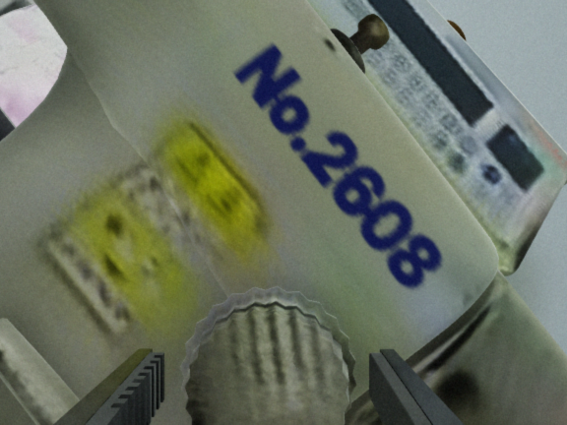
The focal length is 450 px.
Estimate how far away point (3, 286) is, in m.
0.14
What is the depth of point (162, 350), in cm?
13.9
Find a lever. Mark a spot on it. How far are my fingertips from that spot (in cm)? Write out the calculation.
Where the fingertips would meet: at (265, 373), depth ≈ 11.8 cm
Lever: at (29, 382), depth ≈ 11.7 cm
Forward = object depth - fingertip depth = 11.7 - 11.8 = -0.1 cm
Right of the fingertips ≈ -6.1 cm
Down from the fingertips ≈ 0.2 cm
Straight-line distance = sqrt(forward^2 + right^2 + down^2) = sqrt((-0.1)^2 + (-6.1)^2 + 0.2^2) = 6.1 cm
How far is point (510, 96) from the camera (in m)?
0.24
